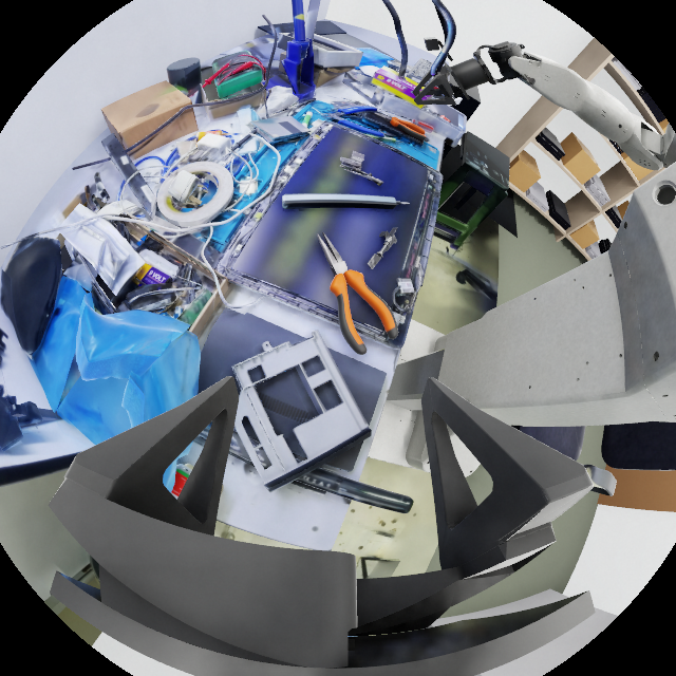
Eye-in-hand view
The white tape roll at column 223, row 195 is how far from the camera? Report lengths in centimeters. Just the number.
32.3
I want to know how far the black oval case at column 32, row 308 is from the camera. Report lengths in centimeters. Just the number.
16.7
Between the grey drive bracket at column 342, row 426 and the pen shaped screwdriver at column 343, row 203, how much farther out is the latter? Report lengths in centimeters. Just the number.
6.4
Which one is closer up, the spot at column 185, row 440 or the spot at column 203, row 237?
spot at column 185, row 440
